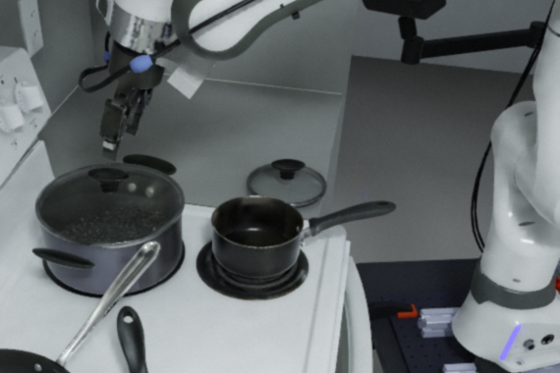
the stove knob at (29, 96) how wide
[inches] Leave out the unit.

1.6

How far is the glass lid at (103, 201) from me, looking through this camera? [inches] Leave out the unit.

42.9

